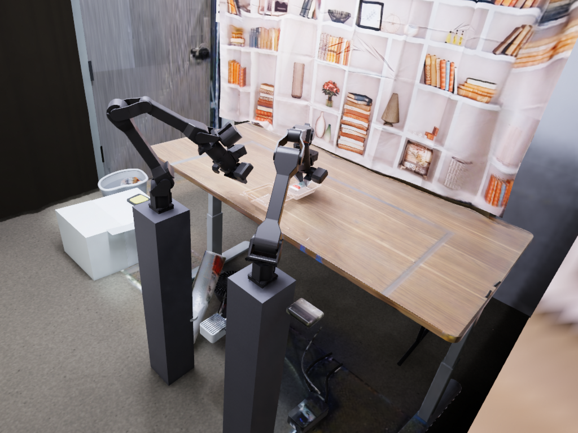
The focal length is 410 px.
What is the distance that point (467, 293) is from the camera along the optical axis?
1.221 m

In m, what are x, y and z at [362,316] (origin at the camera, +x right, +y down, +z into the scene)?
(0.414, 0.560, 2.310)

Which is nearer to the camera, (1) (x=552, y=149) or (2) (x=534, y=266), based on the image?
(1) (x=552, y=149)

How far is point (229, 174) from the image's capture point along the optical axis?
1452 mm

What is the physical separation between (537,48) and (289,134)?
2.752 ft

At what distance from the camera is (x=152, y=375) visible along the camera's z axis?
6.097ft

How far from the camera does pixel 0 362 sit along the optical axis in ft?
6.020

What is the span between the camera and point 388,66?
5.461 feet

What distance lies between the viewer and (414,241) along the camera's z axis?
143.0cm

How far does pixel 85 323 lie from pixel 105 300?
0.575ft

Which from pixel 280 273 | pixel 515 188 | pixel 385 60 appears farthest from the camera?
pixel 515 188

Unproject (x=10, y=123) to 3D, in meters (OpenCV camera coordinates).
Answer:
(-1.672, -0.557, 2.468)

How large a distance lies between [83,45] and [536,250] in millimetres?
3021

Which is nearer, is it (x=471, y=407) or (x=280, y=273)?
(x=280, y=273)

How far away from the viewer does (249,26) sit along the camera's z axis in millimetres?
2072

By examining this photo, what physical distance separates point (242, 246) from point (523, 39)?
1.890 metres

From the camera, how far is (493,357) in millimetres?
2155

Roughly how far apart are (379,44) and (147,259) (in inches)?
48.75

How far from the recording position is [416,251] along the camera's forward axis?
1377mm

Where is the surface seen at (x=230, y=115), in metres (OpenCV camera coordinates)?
(-0.340, -0.580, 2.369)

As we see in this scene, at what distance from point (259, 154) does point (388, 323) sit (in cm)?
117.7

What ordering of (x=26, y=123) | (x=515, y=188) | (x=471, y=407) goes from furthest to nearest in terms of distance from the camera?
(x=26, y=123) > (x=515, y=188) > (x=471, y=407)

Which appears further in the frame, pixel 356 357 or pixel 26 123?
pixel 26 123
